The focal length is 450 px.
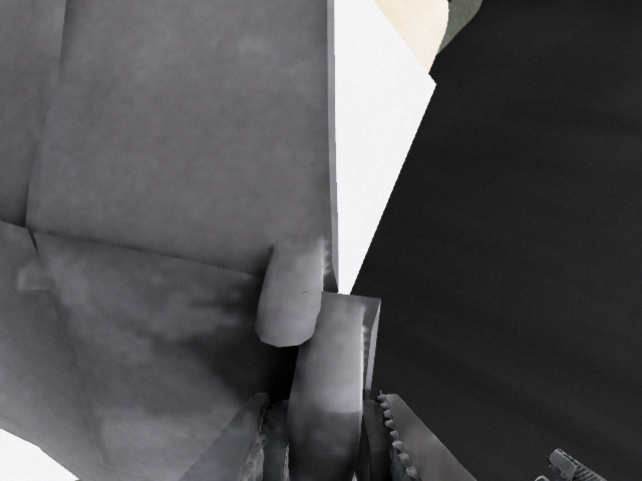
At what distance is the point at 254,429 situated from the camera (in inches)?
3.04

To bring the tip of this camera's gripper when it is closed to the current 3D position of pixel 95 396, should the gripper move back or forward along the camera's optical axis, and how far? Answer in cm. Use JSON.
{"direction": "forward", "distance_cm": 2.3}

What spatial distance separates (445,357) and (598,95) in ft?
2.565

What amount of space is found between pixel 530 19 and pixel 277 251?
143.0cm

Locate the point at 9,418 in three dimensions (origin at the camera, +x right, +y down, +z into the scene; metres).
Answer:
(-0.143, 0.082, 0.205)

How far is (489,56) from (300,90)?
1379mm

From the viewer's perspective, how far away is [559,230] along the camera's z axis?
111.6 centimetres

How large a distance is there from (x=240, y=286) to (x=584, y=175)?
49.28 inches

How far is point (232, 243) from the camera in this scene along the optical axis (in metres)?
0.094

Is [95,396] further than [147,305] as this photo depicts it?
Yes

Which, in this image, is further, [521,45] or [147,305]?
[521,45]

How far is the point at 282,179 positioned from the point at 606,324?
117.4cm

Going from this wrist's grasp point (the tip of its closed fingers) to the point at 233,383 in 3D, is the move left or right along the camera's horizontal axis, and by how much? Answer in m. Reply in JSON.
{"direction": "left", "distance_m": 0.020}

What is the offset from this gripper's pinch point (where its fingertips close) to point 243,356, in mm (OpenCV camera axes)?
(-17, -14, 1)

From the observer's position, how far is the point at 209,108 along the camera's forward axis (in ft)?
0.330

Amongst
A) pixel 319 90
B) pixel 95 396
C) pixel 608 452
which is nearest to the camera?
pixel 319 90

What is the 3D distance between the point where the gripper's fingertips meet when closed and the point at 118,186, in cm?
7.0

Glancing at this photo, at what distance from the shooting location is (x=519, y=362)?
3.726ft

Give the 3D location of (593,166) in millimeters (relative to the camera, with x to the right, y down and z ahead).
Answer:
(679, -184, 1113)

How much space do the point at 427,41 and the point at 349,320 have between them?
1.906 ft

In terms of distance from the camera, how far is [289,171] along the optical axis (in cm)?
9.4

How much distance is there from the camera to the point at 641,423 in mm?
979

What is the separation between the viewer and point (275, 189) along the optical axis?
0.093m

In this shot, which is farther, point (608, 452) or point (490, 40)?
point (490, 40)

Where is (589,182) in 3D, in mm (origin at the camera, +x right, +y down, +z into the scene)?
(669, -144, 1113)

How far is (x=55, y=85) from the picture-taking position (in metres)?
0.112

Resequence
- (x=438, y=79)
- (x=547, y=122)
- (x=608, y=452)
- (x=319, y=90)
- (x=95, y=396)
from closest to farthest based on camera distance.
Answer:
(x=319, y=90), (x=95, y=396), (x=608, y=452), (x=547, y=122), (x=438, y=79)
